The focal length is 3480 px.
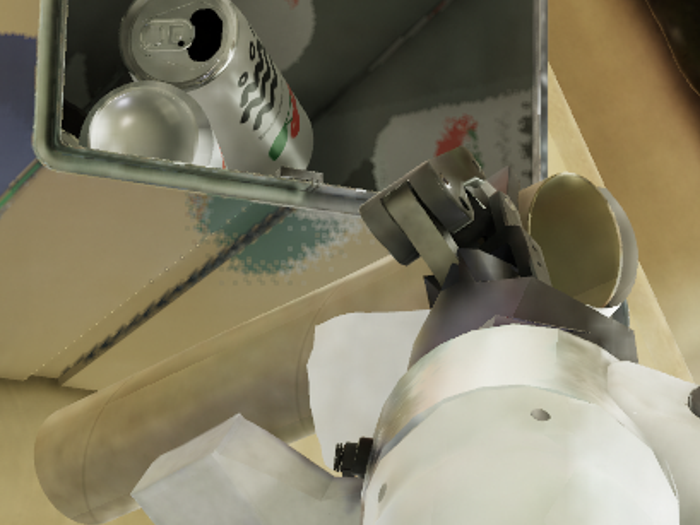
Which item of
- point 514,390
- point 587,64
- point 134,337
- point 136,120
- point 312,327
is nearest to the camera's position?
point 514,390

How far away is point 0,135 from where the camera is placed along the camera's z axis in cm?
147.1

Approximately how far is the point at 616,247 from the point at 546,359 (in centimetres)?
20.4

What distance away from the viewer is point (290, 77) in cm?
165.6

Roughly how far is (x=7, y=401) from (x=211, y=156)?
0.301 metres

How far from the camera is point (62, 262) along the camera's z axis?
1.532 metres

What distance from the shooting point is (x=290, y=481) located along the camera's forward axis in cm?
100.2

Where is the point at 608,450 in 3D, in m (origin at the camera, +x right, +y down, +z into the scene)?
(0.069, 0.050, 0.925)

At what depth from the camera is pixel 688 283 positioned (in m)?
2.246

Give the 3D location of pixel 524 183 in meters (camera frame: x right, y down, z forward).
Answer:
(0.074, -0.033, 1.470)

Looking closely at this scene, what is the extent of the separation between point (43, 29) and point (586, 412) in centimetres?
52.0

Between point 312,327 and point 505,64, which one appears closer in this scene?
point 312,327

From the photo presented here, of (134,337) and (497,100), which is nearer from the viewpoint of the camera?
(497,100)

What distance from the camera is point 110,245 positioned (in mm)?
1506

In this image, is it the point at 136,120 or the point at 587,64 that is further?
the point at 587,64

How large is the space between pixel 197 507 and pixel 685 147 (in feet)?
4.273

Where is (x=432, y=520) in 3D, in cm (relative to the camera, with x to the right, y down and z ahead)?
(2.1, 6.5, 87.2)

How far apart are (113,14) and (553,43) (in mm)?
721

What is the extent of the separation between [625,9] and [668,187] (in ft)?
0.416

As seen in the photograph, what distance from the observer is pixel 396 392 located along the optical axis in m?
0.980

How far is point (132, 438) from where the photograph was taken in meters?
1.271

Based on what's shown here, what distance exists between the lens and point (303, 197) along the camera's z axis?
1.422 meters

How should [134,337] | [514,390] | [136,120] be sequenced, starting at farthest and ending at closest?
1. [134,337]
2. [136,120]
3. [514,390]
